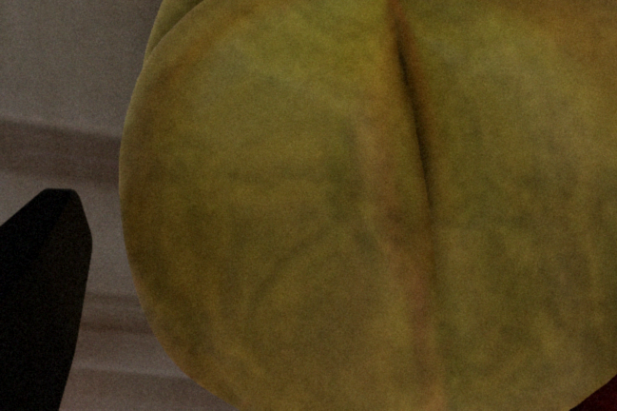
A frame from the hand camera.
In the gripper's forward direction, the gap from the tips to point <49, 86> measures 5.1 cm.
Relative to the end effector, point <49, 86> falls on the left.
